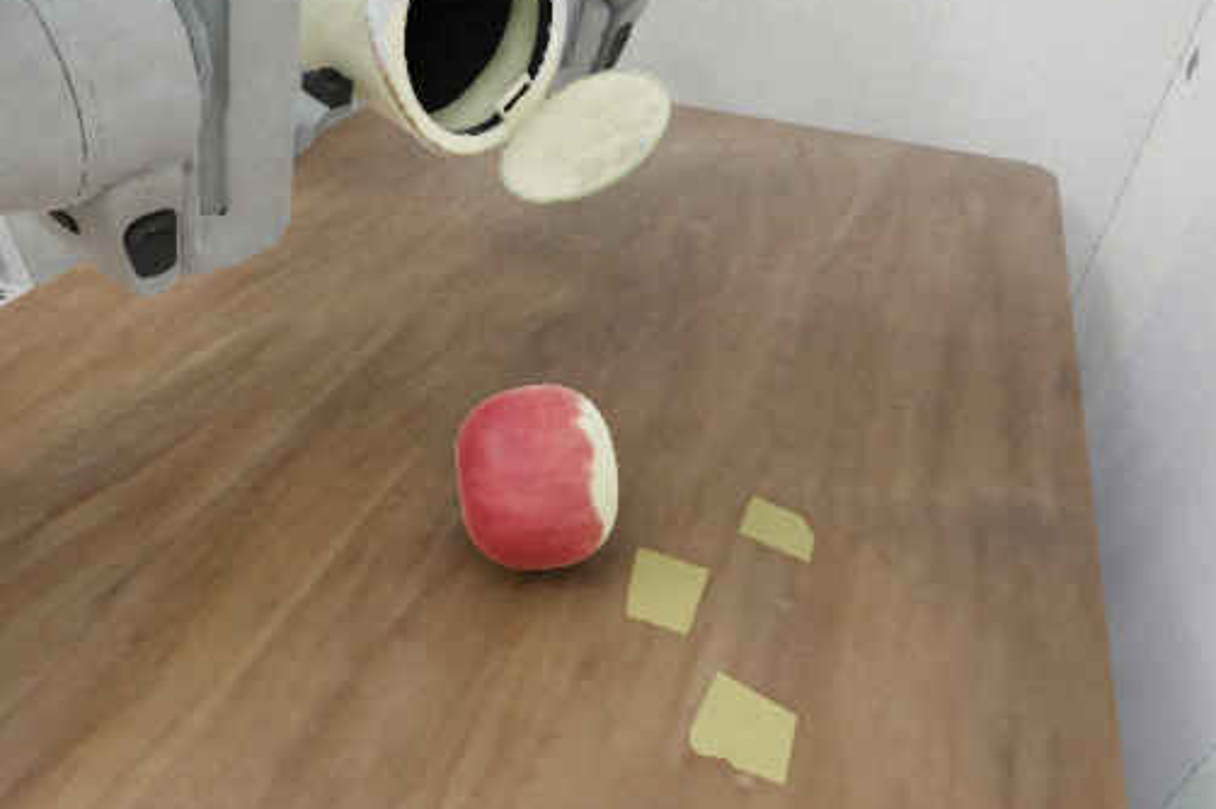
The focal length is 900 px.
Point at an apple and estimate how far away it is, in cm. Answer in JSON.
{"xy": [517, 468], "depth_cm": 32.9}
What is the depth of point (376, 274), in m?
0.570
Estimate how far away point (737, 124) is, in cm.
84.2
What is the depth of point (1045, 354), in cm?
53.9
